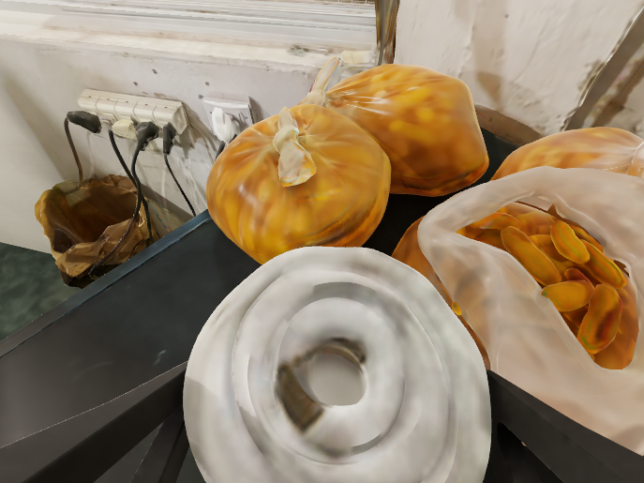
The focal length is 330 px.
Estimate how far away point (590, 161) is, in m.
0.241
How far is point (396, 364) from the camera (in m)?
0.096
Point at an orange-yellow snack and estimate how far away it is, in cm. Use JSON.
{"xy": [605, 309], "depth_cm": 16.9}
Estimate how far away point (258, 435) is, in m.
0.085
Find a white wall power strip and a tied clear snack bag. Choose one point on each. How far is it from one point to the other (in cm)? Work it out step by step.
White wall power strip: pixel (126, 108), depth ≈ 65.9 cm
Tied clear snack bag: pixel (414, 108), depth ≈ 28.8 cm
Offset across the image ≈ 49.1 cm
Depth offset = 65.9 - 28.8 = 37.1 cm
Straight-line distance = √(offset across the image² + depth offset²) = √(49.1² + 37.1²) = 61.5 cm
